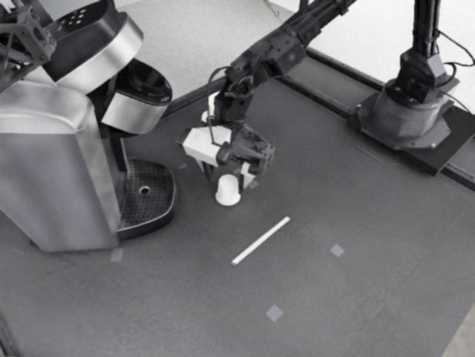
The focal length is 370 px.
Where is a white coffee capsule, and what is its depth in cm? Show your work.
Pixel: (228, 182)
Edges: (228, 174), (228, 205)
Size in pixels = 205 - 174 = 31 px
True size ≈ 6.0 cm
Distance from the camera = focal length * true size / size in pixels = 370 * 6.0 / 31 = 71.6 cm
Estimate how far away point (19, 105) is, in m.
0.420
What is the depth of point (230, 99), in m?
0.595
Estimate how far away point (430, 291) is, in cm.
61.9
